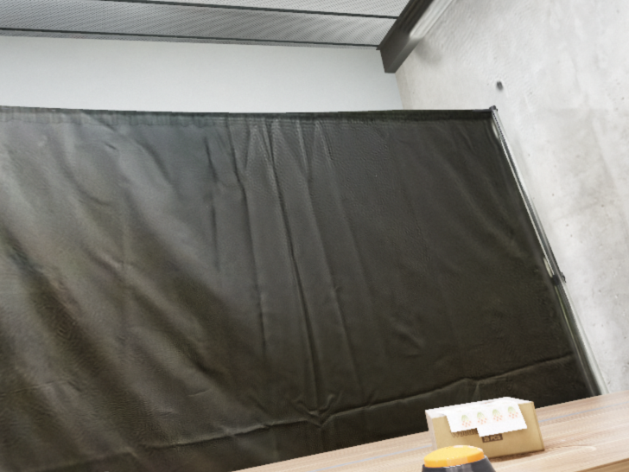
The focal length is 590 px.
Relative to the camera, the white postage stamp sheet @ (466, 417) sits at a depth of 0.8 meters.
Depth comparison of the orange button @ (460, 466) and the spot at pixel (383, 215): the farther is the spot at pixel (383, 215).
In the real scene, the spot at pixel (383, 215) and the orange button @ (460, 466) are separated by 0.9 meters, point to point.
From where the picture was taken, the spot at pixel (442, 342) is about 1.5 meters away.
